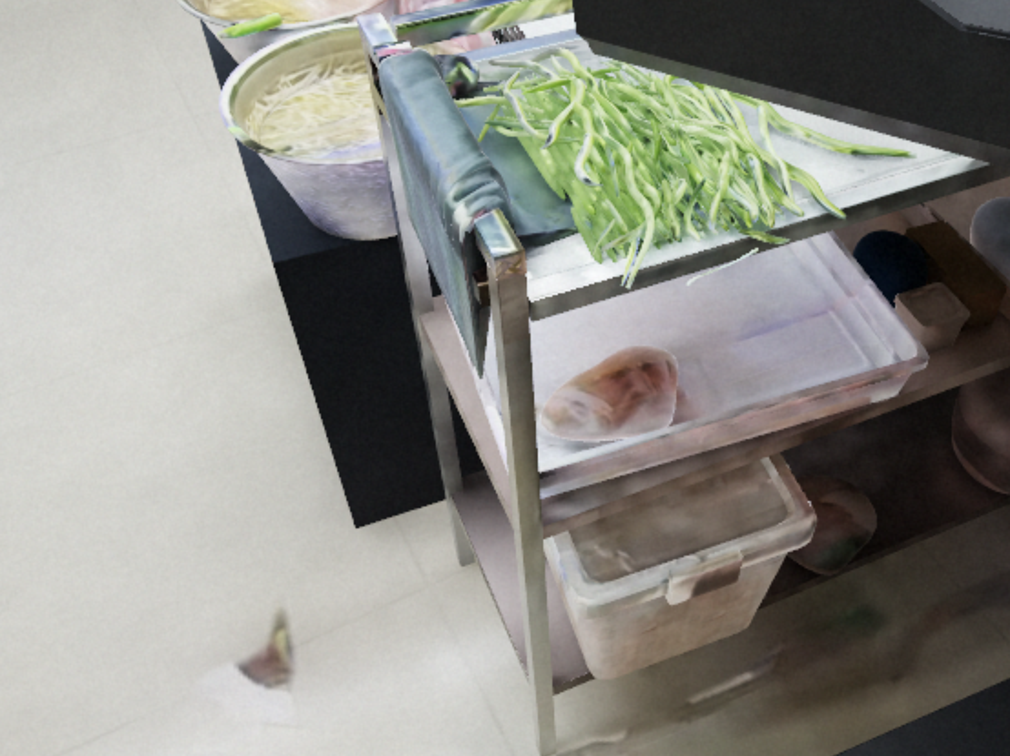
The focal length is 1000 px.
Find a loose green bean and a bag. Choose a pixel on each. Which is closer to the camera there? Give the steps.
Loose green bean: at (773, 122), depth ≈ 98.2 cm
Bag: at (622, 398), depth ≈ 112.1 cm
Comparison: 98.2 < 112.1
Closer to the camera: loose green bean
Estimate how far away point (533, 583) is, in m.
1.146
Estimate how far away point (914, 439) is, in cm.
167.1
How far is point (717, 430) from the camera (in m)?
1.118
